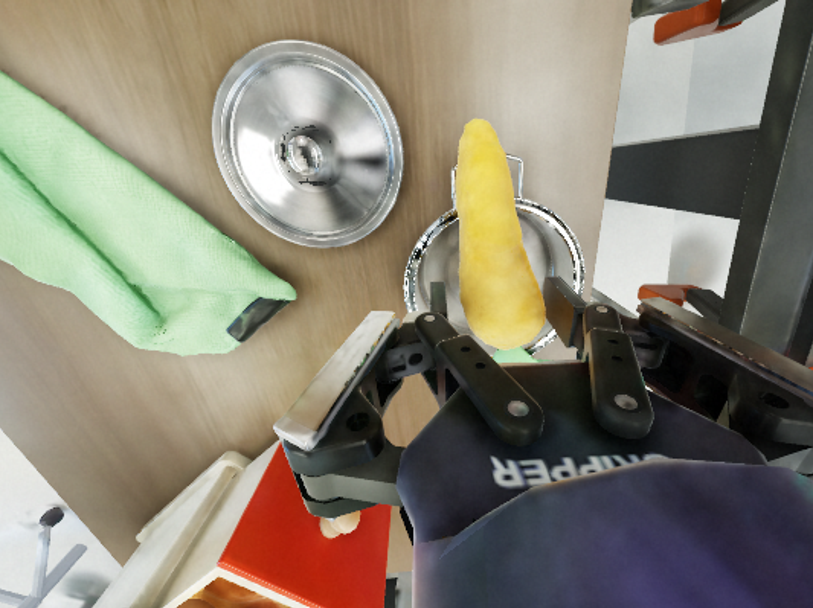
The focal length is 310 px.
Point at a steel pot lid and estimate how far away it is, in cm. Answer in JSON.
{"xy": [299, 139], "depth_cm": 15.4}
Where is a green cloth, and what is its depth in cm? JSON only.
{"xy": [12, 208], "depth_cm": 15.9}
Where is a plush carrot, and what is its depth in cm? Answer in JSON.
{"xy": [505, 322], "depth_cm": 14.8}
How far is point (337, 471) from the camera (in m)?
0.075
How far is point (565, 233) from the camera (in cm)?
16.0
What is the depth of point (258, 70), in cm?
15.2
